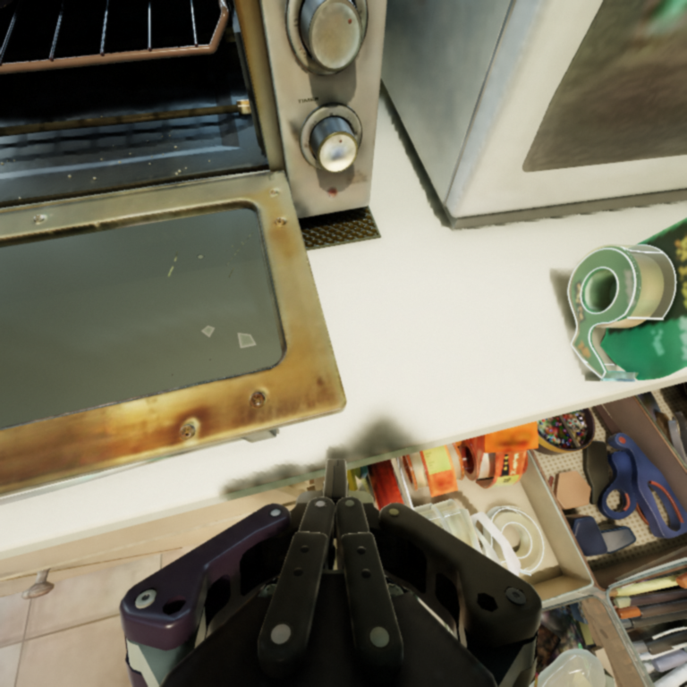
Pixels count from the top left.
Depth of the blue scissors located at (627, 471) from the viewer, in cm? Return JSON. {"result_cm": 37.9}
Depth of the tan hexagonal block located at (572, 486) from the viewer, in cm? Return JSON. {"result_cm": 37.7}
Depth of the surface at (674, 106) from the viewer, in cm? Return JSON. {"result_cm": 22.0}
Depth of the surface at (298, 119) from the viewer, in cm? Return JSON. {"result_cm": 20.9}
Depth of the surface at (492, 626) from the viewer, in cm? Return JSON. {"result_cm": 8.7}
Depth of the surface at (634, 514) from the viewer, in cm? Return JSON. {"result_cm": 37.0}
